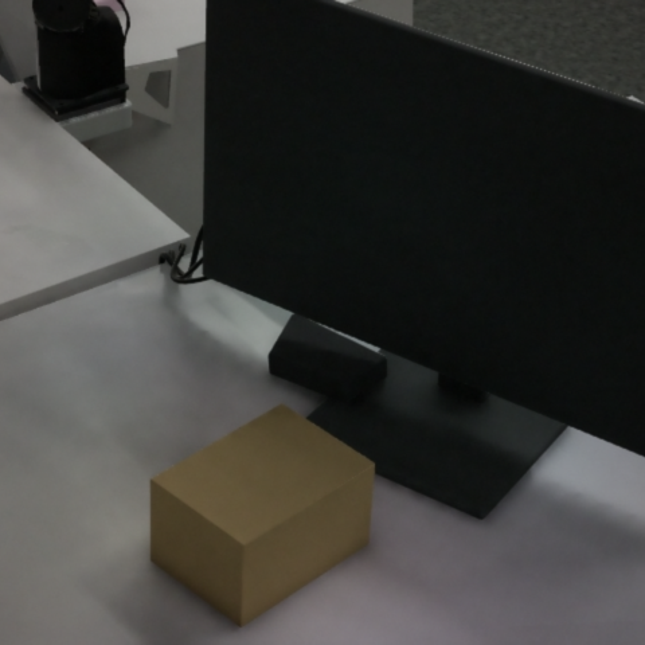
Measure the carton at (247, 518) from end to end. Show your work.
Real size ≈ 18.3 cm
Endpoints: (166, 572), (353, 450)
Apparent size = √((353 - 166)² + (572 - 450)²) = 223 px
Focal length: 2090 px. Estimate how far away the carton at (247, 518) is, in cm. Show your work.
Distance from the camera = focal length × real size / apparent size = 2090 × 18.3 / 223 = 171.5 cm
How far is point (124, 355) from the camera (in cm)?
196.4
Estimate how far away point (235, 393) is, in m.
1.926
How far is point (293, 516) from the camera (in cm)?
165.6
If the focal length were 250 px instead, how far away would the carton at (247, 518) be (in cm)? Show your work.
Distance from the camera = focal length × real size / apparent size = 250 × 18.3 / 223 = 20.5 cm
